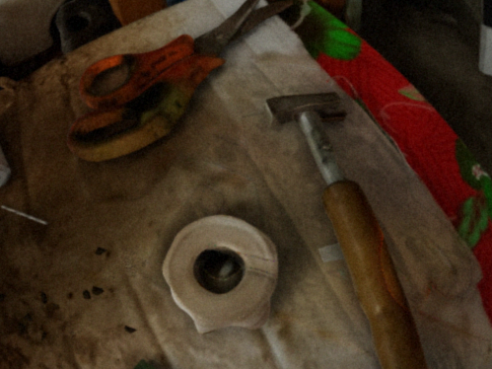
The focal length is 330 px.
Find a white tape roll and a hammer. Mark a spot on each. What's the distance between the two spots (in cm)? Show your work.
White tape roll: pixel (231, 280), depth ≈ 17.7 cm
Hammer: pixel (374, 282), depth ≈ 15.1 cm
Gap across the image ≈ 7.3 cm
Depth gap = 17.7 − 15.1 = 2.6 cm
Distance = √(gap across the image² + depth gap²) = √(7.3² + 2.6²) = 7.7 cm
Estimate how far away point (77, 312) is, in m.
0.18
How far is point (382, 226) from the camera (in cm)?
18.5
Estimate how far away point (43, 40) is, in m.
0.40
